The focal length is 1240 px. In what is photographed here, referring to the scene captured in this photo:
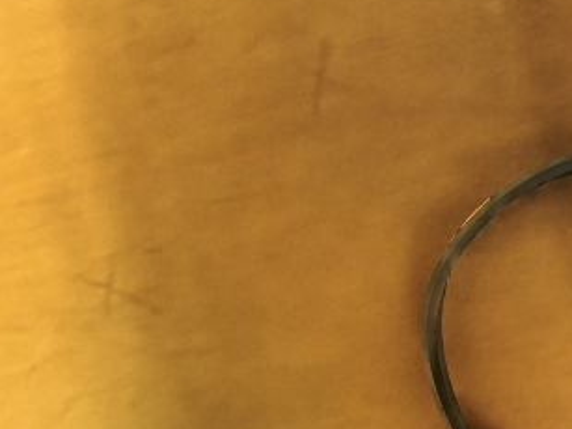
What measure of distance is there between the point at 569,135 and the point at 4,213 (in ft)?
0.416

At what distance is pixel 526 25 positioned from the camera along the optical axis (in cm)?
27.0

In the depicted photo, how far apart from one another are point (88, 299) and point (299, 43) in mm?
74

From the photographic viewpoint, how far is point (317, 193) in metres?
0.277

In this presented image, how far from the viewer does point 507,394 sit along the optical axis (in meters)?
0.276

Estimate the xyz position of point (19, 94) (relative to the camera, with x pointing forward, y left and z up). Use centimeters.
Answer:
(28.2, 5.9, 2.6)

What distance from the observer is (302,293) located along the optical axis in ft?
0.916

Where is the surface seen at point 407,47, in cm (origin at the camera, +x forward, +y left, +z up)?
(27.3, -2.7, 3.6)

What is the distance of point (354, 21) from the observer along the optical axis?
0.274m

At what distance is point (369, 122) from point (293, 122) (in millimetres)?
17

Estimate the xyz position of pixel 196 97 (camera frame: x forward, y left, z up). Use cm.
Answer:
(27.8, 2.0, 2.6)

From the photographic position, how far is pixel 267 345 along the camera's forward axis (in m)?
0.281

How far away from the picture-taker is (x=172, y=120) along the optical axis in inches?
11.00

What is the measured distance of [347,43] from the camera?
27.4 cm

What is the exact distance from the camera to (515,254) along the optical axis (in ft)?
0.897
